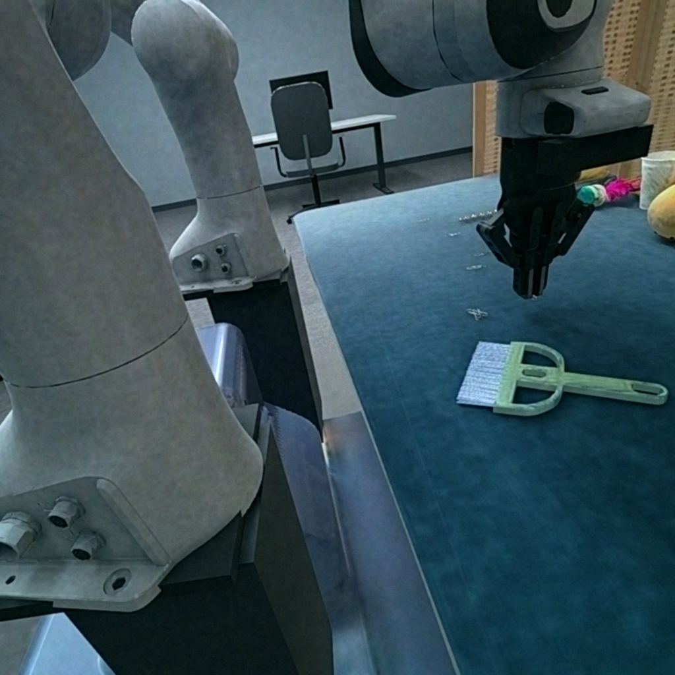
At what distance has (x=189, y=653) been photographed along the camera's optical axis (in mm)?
334

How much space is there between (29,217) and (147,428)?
0.126m

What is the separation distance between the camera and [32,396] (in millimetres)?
232

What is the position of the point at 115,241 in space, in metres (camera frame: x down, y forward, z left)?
(-0.048, 0.217, 0.112)

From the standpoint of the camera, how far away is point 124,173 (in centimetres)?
22.1

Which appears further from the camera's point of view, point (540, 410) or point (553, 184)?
point (553, 184)

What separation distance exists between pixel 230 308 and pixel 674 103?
1.319 m

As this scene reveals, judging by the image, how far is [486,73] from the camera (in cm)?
32.4

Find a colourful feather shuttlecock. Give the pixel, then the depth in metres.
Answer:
(598, 198), 0.780 metres

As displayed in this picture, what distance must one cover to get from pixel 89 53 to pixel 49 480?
0.821ft

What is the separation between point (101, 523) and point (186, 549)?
0.179 feet

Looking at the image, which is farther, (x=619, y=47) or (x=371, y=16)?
(x=619, y=47)

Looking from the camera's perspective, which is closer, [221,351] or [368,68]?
[368,68]

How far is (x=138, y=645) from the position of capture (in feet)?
1.064

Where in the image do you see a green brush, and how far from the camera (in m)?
[499, 376], 0.401 m

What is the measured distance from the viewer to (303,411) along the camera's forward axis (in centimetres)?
85.5

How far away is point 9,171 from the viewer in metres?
0.173

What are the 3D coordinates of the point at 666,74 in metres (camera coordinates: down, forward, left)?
(-0.699, 1.148, -0.876)

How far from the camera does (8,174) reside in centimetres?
17.3
